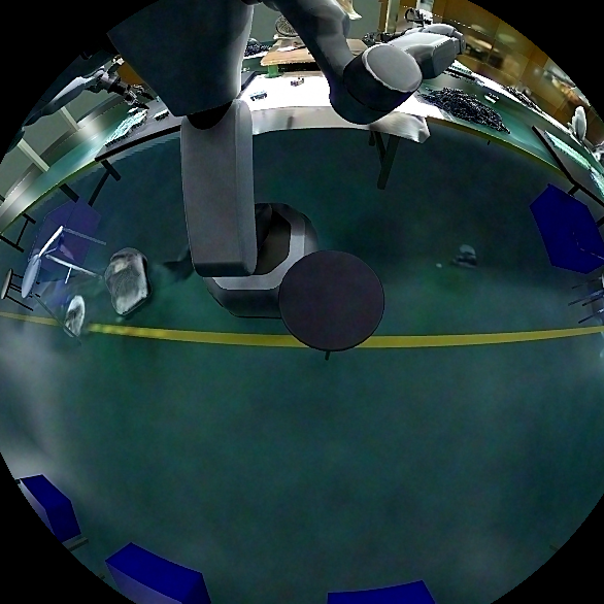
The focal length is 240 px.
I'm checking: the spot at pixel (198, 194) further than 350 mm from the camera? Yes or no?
yes
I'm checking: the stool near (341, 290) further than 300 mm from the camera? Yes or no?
yes
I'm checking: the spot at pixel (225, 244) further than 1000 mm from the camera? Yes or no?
no
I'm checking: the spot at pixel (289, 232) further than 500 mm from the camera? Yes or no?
yes
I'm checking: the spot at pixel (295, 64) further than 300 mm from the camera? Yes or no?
yes
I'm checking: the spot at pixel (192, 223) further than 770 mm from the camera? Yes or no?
no
